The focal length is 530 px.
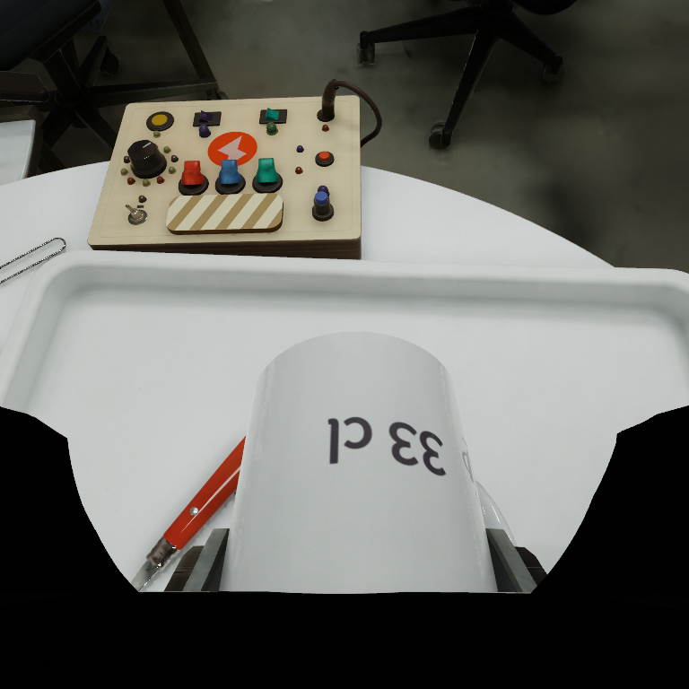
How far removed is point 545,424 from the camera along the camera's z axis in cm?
32.5

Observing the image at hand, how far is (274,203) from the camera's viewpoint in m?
0.379

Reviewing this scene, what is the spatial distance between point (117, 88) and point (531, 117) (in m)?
1.127

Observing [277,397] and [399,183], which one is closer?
[277,397]

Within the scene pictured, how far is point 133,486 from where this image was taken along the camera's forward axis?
319 millimetres

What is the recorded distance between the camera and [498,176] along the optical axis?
4.617 feet

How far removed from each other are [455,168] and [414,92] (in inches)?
12.60

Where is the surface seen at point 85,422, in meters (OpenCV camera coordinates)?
(-0.165, 0.049, 0.341)

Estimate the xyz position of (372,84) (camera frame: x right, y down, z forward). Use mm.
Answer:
(84, -777, 1600)

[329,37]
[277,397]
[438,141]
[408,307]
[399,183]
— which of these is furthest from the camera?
[329,37]

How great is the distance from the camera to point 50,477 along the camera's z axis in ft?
0.051

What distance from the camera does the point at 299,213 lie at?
1.246ft

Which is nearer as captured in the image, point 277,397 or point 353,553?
point 353,553

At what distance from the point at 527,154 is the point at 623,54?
0.533m

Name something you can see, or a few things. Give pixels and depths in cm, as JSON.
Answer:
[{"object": "desk chair", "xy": [488, 28], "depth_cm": 145.1}, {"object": "red-handled spoon", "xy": [172, 536], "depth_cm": 29.4}]

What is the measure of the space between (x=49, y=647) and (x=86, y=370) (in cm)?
38.1

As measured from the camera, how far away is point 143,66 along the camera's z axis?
5.539 feet

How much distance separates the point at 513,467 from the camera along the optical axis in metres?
0.314
